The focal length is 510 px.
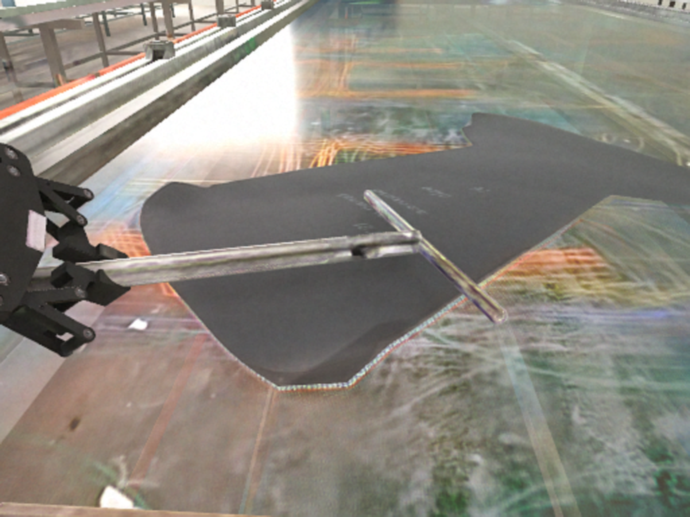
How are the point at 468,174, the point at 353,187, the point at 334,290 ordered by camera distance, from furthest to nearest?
the point at 468,174 → the point at 353,187 → the point at 334,290

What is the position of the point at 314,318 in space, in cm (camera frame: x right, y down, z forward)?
(-1.7, 3.3, 27.9)

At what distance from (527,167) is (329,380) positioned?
0.336 meters

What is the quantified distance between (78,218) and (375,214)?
209 mm

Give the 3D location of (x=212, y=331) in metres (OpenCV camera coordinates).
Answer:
(-0.071, 0.039, 0.268)

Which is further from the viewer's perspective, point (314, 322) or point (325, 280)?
point (325, 280)

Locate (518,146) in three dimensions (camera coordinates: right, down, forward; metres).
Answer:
(0.185, -0.120, 0.539)

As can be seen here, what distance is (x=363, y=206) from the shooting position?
0.405 metres

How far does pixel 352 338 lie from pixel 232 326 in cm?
6.5

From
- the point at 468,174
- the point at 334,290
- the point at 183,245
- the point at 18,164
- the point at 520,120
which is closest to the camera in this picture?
the point at 18,164

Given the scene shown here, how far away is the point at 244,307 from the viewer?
0.287 m

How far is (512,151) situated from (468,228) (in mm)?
193

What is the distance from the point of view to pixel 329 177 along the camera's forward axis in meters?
0.454

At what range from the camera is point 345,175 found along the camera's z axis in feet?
1.500

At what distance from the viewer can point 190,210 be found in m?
0.394

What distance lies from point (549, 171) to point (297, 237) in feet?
0.853

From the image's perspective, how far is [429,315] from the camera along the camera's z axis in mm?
282

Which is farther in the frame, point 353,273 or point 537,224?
point 537,224

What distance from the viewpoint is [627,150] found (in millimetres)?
526

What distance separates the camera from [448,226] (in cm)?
37.5

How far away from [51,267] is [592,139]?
534 mm

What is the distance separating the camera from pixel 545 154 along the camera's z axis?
517 mm

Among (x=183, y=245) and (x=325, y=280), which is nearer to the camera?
(x=325, y=280)
